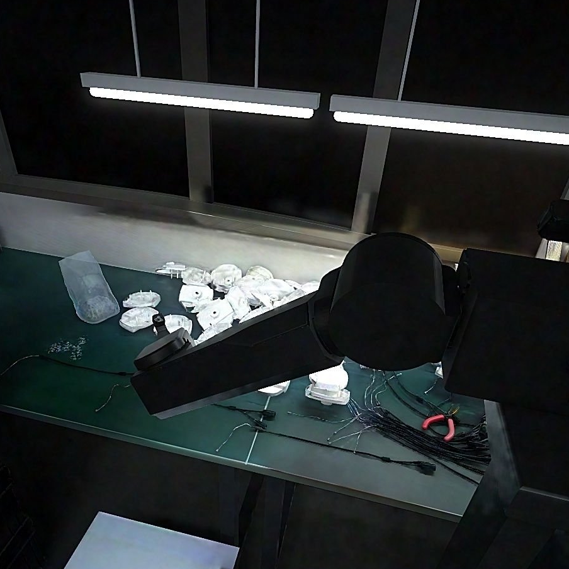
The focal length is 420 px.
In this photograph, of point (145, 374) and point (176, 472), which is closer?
point (145, 374)

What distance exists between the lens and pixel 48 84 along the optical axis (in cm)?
147.2

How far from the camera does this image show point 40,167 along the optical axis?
1.645 meters

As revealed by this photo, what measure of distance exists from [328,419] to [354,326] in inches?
26.62

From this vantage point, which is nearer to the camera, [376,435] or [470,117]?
[470,117]

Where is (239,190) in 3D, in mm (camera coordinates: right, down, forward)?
(-160, -333, 1509)

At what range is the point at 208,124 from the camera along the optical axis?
139.6 centimetres

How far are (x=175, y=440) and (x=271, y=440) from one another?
22.2 centimetres

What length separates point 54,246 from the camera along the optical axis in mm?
1678

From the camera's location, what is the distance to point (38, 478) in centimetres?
164.4

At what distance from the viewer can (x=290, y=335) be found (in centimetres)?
48.3

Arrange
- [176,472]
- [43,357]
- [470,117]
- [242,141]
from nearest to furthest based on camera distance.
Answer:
[470,117]
[43,357]
[242,141]
[176,472]

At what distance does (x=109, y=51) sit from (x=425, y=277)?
4.588 feet

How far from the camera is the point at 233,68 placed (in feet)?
4.322

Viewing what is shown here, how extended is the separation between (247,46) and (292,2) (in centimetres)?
17.1

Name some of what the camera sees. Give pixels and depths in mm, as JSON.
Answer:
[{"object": "white housing", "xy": [135, 323], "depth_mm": 1311}]

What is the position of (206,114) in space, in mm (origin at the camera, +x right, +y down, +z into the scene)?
(-252, -550, 1382)

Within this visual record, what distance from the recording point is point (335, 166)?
1393 mm
